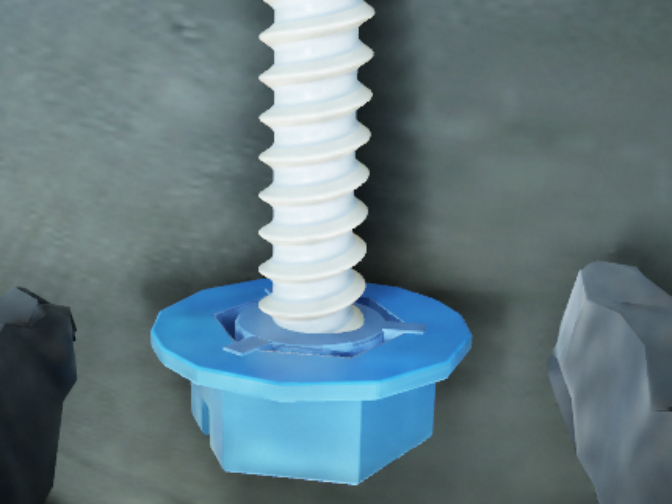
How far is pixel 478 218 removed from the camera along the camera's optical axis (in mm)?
110

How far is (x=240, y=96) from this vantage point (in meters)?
0.10

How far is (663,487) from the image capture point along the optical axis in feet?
0.24

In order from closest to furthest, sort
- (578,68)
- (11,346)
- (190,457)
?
1. (11,346)
2. (578,68)
3. (190,457)

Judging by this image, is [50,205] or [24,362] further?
[50,205]

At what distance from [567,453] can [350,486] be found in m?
0.03

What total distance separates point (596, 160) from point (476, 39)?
2.1cm

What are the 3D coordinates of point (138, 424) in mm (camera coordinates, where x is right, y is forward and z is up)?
(-28, 124, -25)

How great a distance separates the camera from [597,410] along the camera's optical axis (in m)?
0.09

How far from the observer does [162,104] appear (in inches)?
3.94

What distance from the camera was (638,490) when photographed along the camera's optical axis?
0.255 feet

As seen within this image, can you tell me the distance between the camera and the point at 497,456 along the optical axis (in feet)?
0.43

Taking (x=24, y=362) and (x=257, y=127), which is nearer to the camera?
(x=24, y=362)

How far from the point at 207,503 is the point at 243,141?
60 mm

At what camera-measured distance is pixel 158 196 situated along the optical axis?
0.11 m

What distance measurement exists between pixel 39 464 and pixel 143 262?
32 millimetres

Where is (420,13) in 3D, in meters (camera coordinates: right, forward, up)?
(0.009, 0.096, 0.026)
